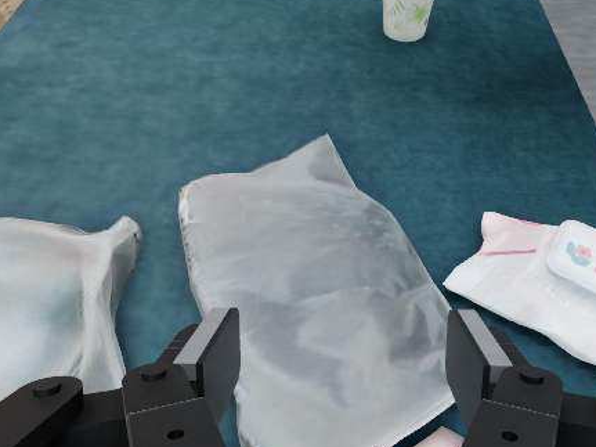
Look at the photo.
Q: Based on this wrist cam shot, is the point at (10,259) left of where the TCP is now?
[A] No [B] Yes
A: [B] Yes
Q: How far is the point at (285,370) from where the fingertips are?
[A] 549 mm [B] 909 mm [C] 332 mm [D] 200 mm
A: [D] 200 mm
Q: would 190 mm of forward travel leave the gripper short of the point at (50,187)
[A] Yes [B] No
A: [A] Yes
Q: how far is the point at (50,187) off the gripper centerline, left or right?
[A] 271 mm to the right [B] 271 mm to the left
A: [B] 271 mm to the left
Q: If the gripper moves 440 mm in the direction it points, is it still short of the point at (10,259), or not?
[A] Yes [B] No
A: [B] No
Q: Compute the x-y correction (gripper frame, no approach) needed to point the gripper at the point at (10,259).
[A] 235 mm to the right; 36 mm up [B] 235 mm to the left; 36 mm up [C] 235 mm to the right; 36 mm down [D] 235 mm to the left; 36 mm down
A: [D] 235 mm to the left; 36 mm down
